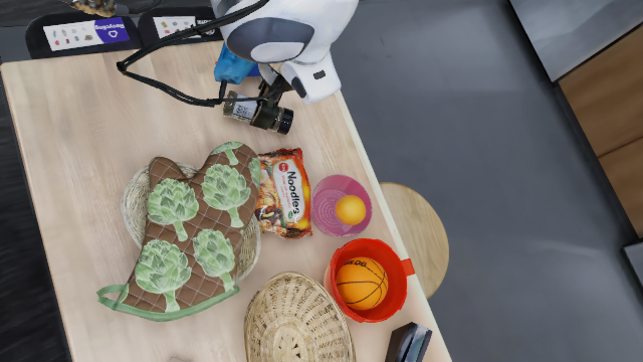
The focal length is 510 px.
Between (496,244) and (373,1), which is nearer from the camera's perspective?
(496,244)

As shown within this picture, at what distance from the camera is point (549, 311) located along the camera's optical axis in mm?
2344

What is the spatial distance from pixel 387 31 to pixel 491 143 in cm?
77.1

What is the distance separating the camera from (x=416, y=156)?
2365mm

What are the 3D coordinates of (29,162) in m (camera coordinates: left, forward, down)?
(0.453, 0.791, -0.029)

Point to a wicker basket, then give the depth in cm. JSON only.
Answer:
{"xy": [266, 340], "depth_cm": 80.1}

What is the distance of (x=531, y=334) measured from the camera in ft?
7.428

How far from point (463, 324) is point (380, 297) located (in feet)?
4.781

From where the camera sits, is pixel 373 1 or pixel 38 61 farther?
pixel 373 1

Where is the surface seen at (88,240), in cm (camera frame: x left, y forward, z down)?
(35.8, 78.3, 9.2)

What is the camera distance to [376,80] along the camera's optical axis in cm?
243.0

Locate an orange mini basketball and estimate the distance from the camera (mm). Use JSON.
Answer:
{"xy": [371, 281], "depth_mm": 836}

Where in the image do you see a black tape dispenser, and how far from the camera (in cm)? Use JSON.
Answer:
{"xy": [409, 339], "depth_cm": 86.3}

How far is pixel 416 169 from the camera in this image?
2.339 meters

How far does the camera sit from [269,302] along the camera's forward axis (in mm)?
803

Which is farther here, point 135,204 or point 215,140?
point 215,140

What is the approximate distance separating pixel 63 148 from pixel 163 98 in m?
0.187

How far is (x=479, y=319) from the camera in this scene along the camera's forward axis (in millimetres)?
2189

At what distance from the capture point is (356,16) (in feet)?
8.282

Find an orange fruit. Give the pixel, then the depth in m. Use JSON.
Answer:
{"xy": [349, 212], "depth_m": 0.908}

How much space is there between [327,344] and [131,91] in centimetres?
54.9
